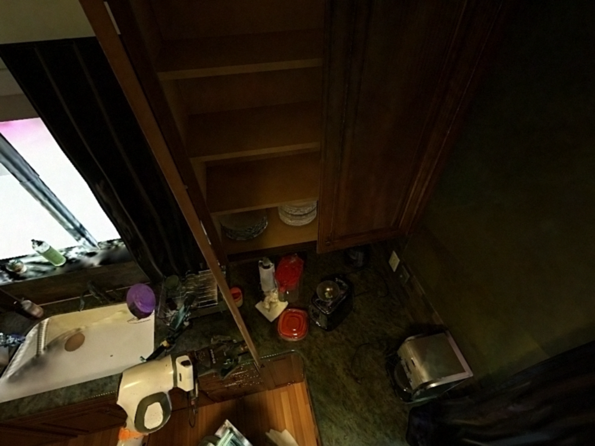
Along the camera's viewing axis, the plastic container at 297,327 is one hundred forty-three centimetres out.
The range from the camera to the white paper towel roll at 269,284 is one hundred fifty-nine centimetres.
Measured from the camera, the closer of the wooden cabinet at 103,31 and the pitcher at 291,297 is the wooden cabinet.
